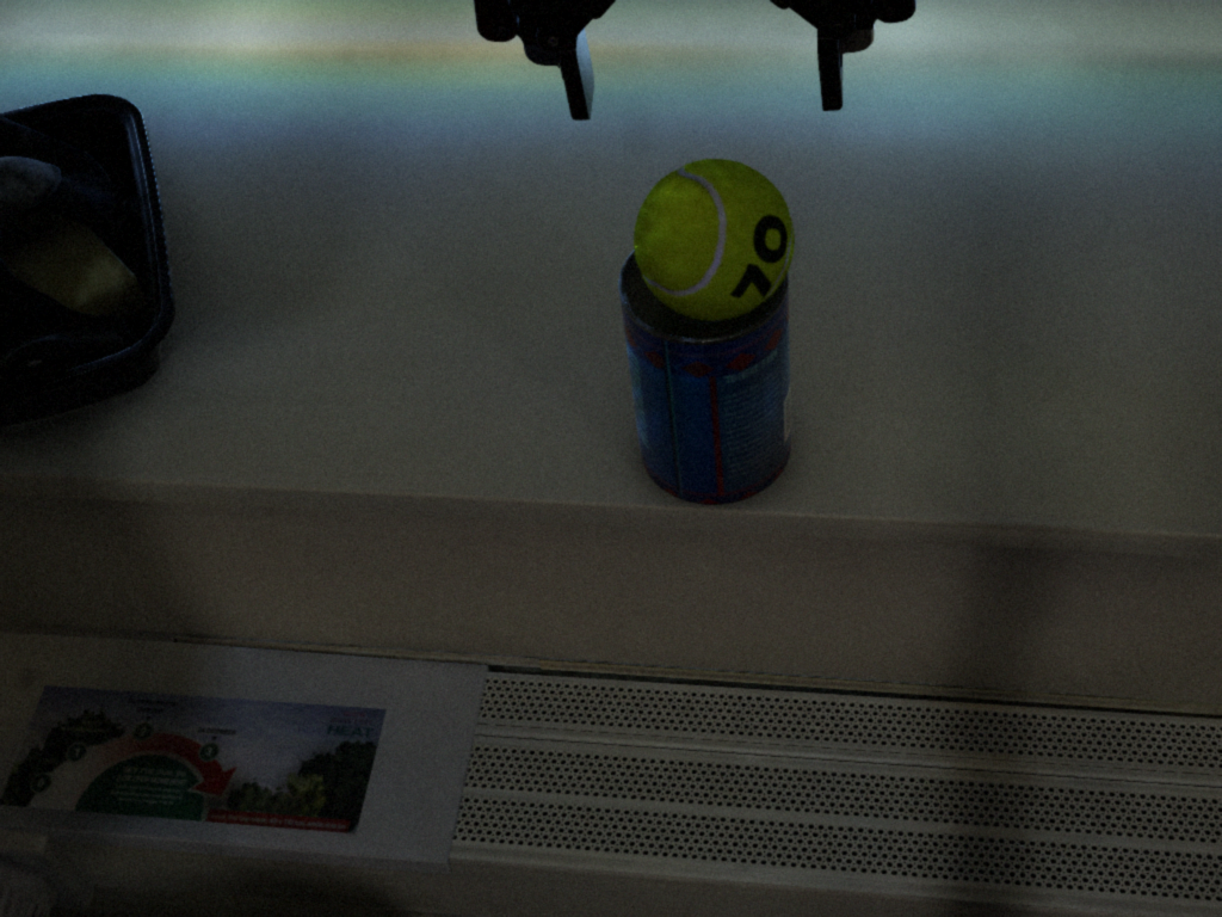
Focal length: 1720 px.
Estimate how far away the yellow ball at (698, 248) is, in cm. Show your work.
True size ≈ 6.6 cm
Edges: (644, 281), (783, 198)
Apparent size = √((783 − 644)² + (281 − 198)²) = 162 px
Distance from the camera = focal length × true size / apparent size = 1720 × 6.6 / 162 = 70.1 cm
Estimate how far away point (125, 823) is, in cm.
92.4
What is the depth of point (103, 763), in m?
0.948
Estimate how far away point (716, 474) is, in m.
0.789
